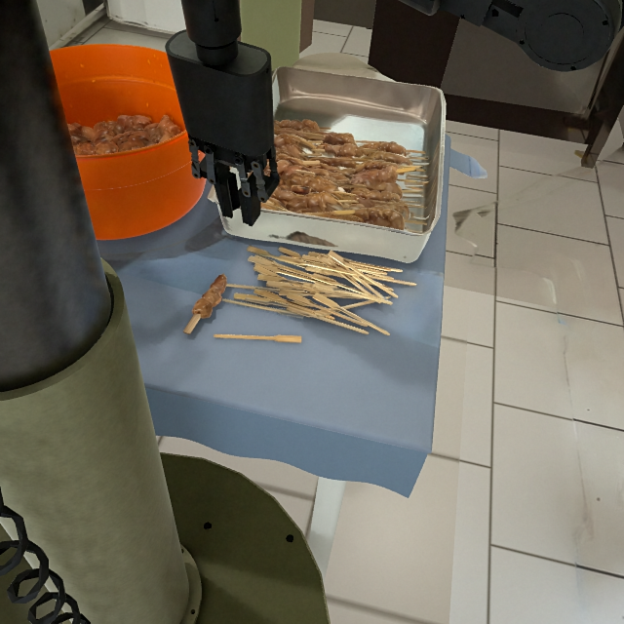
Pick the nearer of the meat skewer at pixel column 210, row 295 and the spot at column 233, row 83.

the spot at column 233, row 83

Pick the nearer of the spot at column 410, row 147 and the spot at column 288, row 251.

the spot at column 288, row 251

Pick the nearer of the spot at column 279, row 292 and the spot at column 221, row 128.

the spot at column 221, row 128

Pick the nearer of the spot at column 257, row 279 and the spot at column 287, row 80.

the spot at column 257, row 279

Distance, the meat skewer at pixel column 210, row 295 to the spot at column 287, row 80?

54.1cm

